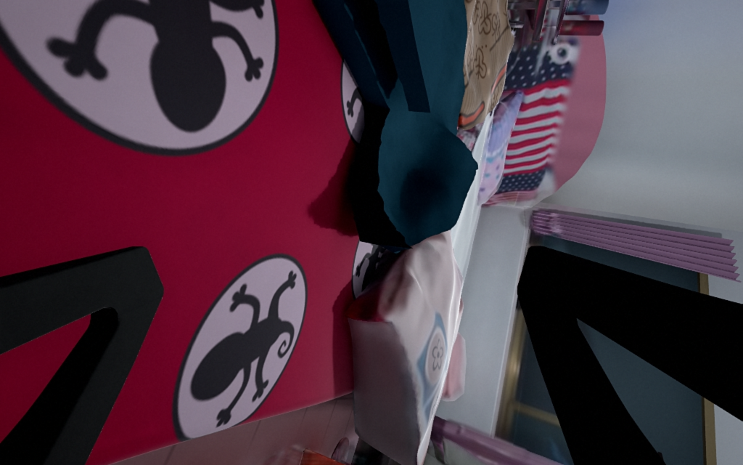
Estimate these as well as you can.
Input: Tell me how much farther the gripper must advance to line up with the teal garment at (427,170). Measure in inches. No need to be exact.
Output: Around 13 in.
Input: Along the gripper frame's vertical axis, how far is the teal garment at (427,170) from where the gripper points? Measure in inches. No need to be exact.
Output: 4 in down.
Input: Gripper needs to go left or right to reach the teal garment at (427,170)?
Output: Right.
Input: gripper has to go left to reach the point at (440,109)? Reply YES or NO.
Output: NO.
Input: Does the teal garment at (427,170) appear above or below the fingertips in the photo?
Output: Above.
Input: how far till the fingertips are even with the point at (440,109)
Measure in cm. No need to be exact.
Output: Around 42 cm.
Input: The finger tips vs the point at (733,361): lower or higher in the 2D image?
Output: Higher.
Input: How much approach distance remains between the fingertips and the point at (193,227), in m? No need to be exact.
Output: Around 0.08 m.
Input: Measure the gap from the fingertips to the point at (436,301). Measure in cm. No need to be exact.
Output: Around 36 cm.
